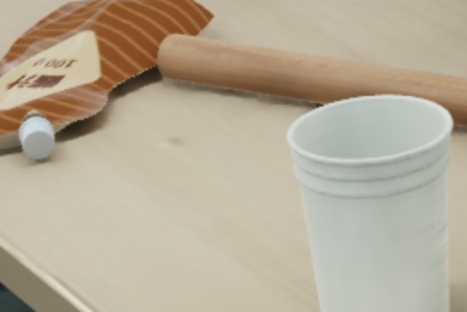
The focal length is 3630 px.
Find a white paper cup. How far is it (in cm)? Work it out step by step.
Location: (401, 204)
Edges: (306, 228), (447, 228)
Size in the image = 447 - 306 = 141 px
True size ≈ 6.3 cm
Depth = focal length · true size / size in the image = 3630 · 6.3 / 141 = 162.2 cm
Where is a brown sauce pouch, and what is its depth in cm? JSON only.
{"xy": [47, 86], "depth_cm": 196.3}
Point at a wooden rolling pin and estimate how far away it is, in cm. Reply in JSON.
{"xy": [457, 95], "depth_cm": 185.7}
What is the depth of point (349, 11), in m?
2.048
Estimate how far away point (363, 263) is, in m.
1.610
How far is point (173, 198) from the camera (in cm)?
183.3
